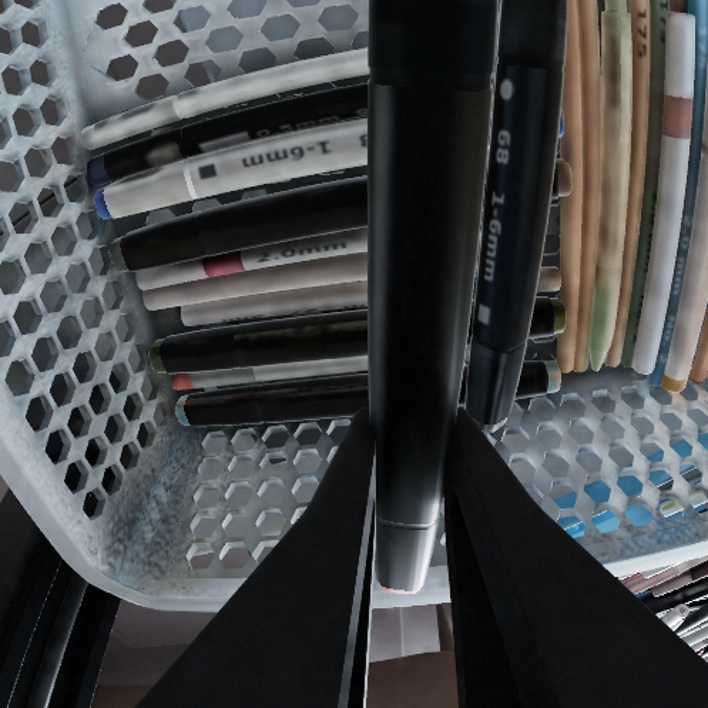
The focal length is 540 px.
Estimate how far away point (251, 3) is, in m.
0.13
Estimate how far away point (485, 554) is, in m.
0.07
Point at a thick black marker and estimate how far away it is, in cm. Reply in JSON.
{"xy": [505, 272], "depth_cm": 15.0}
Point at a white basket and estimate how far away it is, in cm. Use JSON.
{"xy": [160, 546], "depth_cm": 18.5}
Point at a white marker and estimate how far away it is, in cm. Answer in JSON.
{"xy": [309, 143], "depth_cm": 14.6}
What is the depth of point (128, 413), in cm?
48.1
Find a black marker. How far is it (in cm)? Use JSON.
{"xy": [439, 157], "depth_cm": 5.7}
